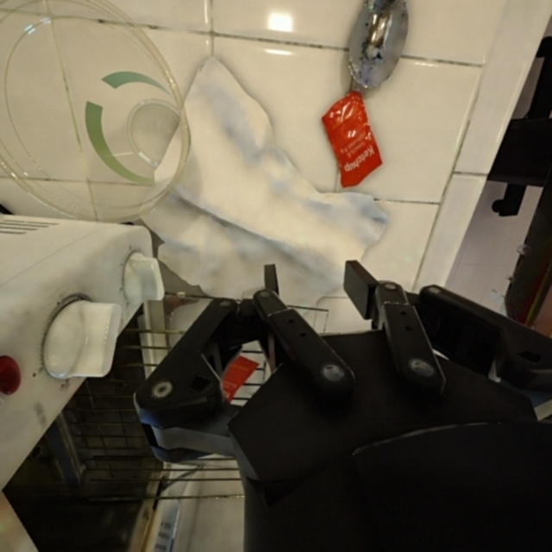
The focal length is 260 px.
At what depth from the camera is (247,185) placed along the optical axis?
0.226m

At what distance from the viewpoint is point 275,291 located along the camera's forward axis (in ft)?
0.429

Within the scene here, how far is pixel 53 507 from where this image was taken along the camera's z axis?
0.983ft

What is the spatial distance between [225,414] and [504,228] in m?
1.682

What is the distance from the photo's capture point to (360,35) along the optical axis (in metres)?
0.193

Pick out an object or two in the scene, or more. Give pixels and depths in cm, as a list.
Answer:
- metal utensil (373, 28): 19.6 cm

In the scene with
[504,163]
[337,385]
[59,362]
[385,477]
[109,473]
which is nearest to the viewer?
[385,477]

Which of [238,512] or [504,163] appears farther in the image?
[504,163]

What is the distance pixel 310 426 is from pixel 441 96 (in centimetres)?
27.9

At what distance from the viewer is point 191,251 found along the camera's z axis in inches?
9.16

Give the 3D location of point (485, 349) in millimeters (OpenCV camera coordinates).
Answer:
(89, 32, 110)

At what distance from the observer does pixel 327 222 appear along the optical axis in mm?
259

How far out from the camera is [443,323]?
0.127 m

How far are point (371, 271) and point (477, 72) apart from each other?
0.189m

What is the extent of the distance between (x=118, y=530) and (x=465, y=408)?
1.327 feet

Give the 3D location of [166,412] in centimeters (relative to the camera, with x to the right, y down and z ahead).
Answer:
(-3.0, 3.7, 7.0)

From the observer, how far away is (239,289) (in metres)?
0.271

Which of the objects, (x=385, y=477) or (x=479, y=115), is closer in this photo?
(x=385, y=477)
